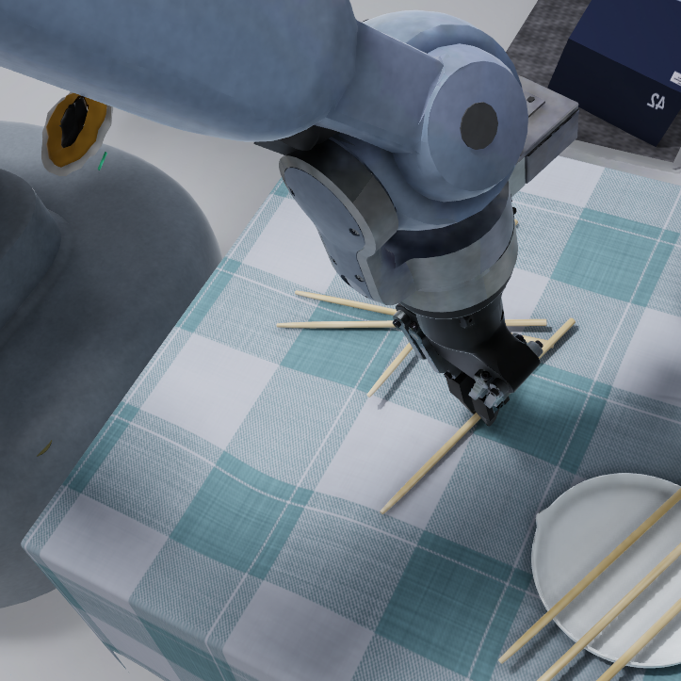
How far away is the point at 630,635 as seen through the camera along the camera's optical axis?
60.5 centimetres

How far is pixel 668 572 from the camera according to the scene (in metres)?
0.624

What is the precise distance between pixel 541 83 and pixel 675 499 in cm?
98.0

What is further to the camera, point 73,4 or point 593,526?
point 593,526

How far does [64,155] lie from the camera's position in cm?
99.4

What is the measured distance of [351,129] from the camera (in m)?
0.388

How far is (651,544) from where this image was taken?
2.084 feet

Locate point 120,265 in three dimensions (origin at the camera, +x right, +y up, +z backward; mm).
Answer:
(-235, 80, -1074)

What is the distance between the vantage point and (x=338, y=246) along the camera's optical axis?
0.454 m

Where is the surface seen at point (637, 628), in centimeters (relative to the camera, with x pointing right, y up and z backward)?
(17.4, -16.9, -60.7)

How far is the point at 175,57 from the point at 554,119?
237 millimetres

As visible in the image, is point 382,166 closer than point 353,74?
No

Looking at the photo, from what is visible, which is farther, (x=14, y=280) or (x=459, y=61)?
(x=14, y=280)

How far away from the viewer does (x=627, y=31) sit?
1365 mm

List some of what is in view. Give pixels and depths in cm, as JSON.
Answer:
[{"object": "wooden chopstick", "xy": [472, 423], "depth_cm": 69.7}, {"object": "navy shoe box", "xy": [635, 49], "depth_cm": 134.3}]

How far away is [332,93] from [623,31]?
1.114 metres

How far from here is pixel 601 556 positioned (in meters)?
0.635

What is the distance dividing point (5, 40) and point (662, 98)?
1151 mm
